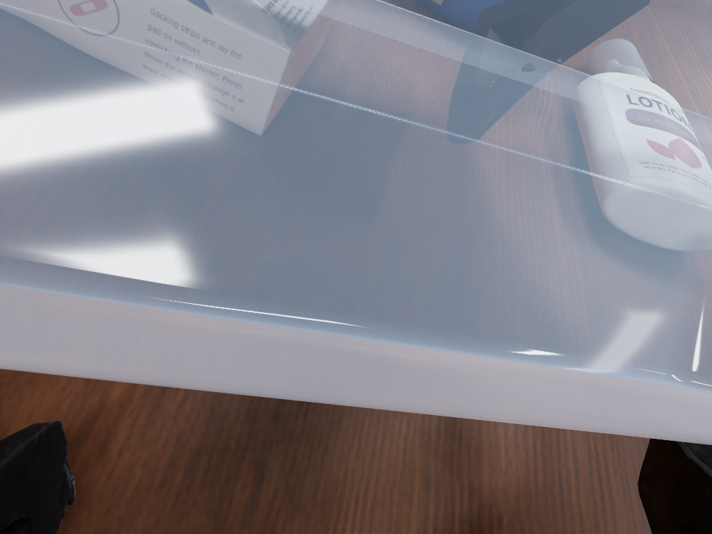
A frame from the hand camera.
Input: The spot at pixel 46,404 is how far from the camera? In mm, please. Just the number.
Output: 125
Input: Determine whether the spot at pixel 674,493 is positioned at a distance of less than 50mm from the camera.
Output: no
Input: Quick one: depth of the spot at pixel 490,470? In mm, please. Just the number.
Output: 157
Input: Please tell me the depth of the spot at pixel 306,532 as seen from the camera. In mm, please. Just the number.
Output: 129
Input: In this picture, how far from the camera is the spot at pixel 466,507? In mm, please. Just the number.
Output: 147
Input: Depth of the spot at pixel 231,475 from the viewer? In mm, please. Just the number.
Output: 130
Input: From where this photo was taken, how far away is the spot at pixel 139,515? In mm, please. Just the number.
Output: 118
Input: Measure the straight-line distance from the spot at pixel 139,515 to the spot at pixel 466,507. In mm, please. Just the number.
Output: 78
